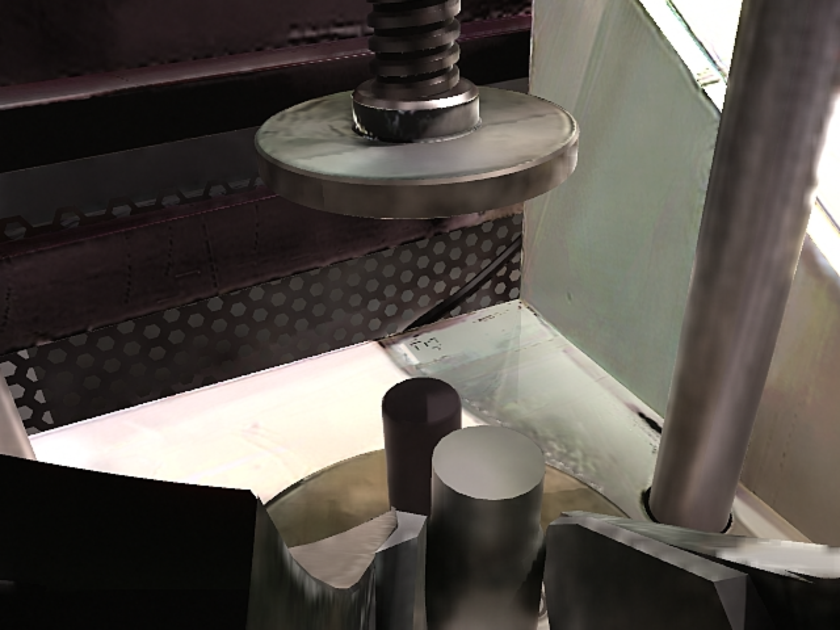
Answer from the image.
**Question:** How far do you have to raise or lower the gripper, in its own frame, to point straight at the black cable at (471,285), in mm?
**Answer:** Down: 108 mm.

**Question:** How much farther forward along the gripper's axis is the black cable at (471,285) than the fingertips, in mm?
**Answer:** Roughly 271 mm.

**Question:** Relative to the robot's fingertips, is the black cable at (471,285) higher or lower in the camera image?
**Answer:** Higher.

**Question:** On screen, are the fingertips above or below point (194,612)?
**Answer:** Above.

